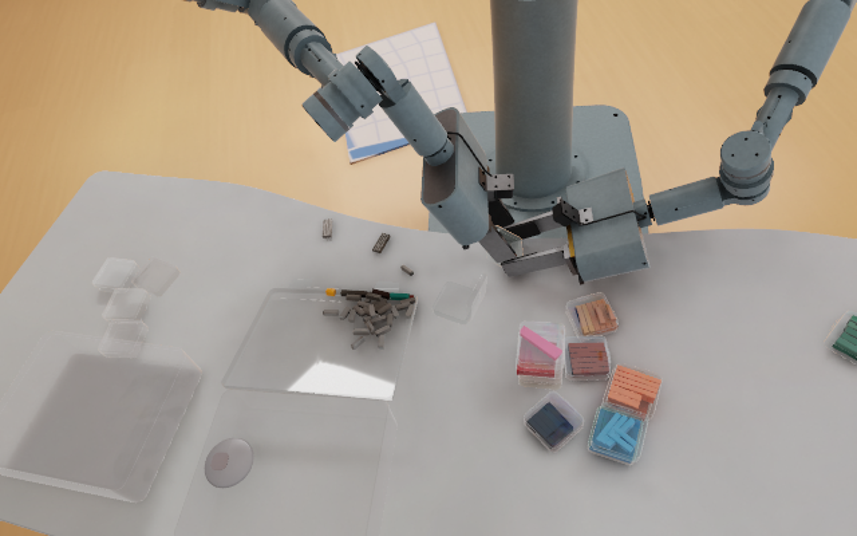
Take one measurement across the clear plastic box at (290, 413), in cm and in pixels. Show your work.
True size ≈ 22.5 cm
Edges: (219, 402), (396, 430)
Apparent size = √((396 - 219)² + (430 - 402)²) = 179 px
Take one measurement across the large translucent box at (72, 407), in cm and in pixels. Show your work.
True size ≈ 22.8 cm
Edges: (5, 393), (176, 429)
Apparent size = √((176 - 5)² + (429 - 393)²) = 175 px
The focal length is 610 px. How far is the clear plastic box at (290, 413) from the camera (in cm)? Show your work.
Depth = focal length · true size / apparent size = 610 · 22.5 / 179 = 76.7 cm
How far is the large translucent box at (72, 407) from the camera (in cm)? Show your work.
Depth = focal length · true size / apparent size = 610 · 22.8 / 175 = 79.5 cm
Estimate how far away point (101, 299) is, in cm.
93.8
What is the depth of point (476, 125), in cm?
162.6
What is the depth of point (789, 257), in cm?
81.4
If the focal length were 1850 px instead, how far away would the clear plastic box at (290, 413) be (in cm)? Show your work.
Depth = focal length · true size / apparent size = 1850 · 22.5 / 179 = 232.5 cm
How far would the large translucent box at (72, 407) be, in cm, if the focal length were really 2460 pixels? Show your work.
Depth = focal length · true size / apparent size = 2460 · 22.8 / 175 = 320.5 cm
